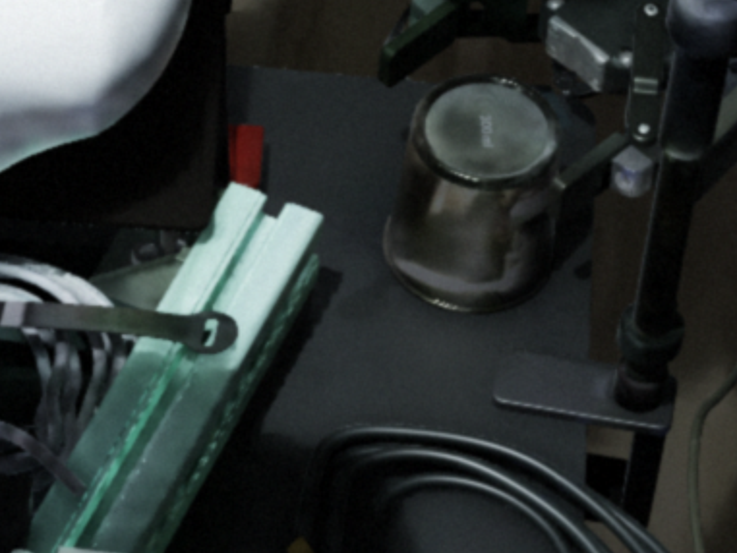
depth check: pixel x=708, y=495 vs pixel x=575, y=376, which is farther
Reply in plain English.
Answer:
Pixel x=708, y=495.
How far is it from the black cable strap @ x=103, y=323 over to pixel x=246, y=151, in m? Reply in plain English.
Answer:
0.14 m or so.
Depth to pixel x=246, y=151, please. Measure in m. Reply in plain English.
Answer:
Pixel x=246, y=151 sits about 2.06 m away.
Could you estimate how far the black cable strap @ x=103, y=323 is from the camera, in m? Reply in plain English.
Answer:
I'd say 1.96 m.
What's the depth to the metallic cup @ x=494, y=242, in m? Reply in plain English.
Answer:
Maybe 2.02 m.
how far away is pixel x=583, y=374 from the camera in this shot
Measure in m. Reply in plain English.
Answer:
Somewhere near 2.02 m.
distance from camera to pixel x=385, y=178, in m? Reply in plain English.
Answer:
I'd estimate 2.08 m.
Distance of pixel x=211, y=265 from the lens, in m? Reply in plain English.
Answer:
1.98 m or so.
